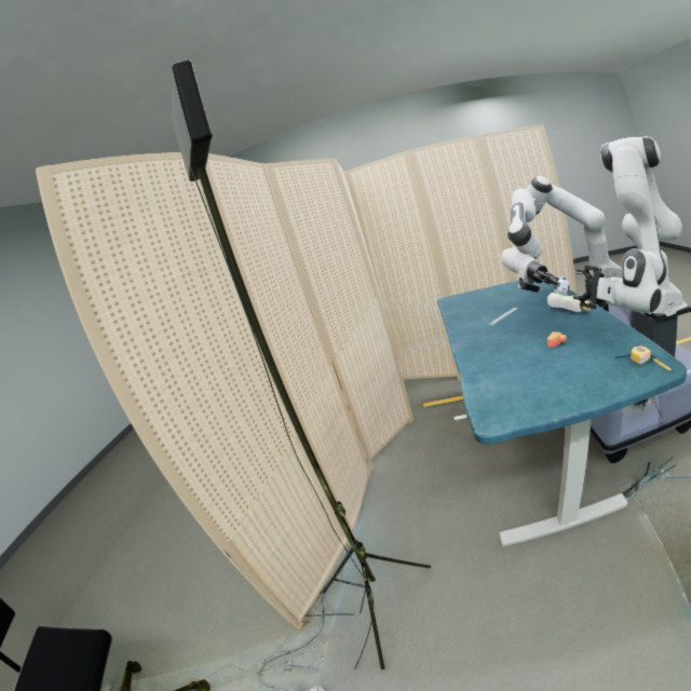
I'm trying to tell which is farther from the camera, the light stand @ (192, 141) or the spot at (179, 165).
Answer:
spot at (179, 165)
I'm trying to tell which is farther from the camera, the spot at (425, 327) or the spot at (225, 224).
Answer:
spot at (425, 327)
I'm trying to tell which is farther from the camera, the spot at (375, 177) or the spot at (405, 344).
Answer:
spot at (405, 344)
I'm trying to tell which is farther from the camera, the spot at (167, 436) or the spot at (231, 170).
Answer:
spot at (231, 170)
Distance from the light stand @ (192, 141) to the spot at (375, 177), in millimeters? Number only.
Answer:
1929
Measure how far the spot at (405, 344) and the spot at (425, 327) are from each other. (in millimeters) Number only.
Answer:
209
